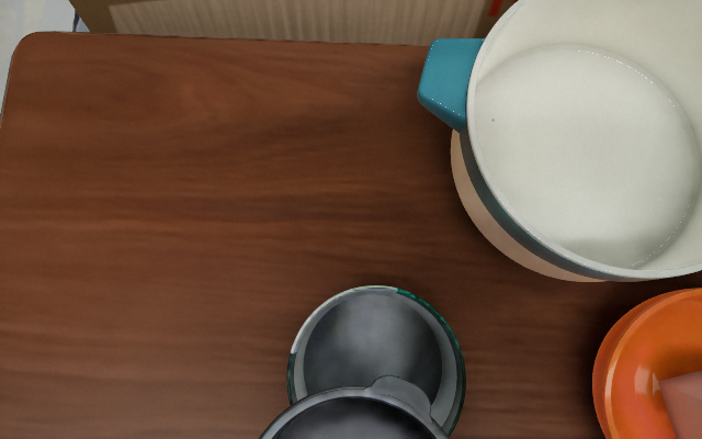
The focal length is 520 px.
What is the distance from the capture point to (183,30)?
0.309 m

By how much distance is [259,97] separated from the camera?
266 mm

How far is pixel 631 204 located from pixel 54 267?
0.904 feet

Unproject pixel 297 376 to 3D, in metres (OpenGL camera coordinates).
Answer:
(-0.021, -0.063, -0.209)

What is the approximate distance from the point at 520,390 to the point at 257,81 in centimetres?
19.5

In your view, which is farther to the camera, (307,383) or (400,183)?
(400,183)

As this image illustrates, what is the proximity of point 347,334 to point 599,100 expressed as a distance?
6.59 inches

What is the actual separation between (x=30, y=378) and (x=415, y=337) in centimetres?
17.7

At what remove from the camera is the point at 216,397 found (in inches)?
9.36

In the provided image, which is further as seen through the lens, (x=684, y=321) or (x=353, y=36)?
(x=353, y=36)

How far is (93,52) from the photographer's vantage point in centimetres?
27.2

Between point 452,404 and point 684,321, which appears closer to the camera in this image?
point 452,404

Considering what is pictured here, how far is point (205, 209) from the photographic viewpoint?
255 mm

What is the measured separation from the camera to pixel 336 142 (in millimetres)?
261

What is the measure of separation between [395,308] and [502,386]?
0.060 m

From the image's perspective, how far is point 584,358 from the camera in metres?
0.239

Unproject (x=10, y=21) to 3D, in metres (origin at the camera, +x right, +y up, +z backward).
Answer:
(-0.722, 0.419, -1.111)

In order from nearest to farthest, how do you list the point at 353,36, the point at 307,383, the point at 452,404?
the point at 452,404, the point at 307,383, the point at 353,36

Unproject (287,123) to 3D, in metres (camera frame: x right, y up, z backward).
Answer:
(-0.032, 0.048, -0.263)

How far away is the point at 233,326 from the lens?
24.4 cm

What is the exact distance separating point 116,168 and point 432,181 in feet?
0.512

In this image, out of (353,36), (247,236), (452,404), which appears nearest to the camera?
(452,404)

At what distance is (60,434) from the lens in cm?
23.5
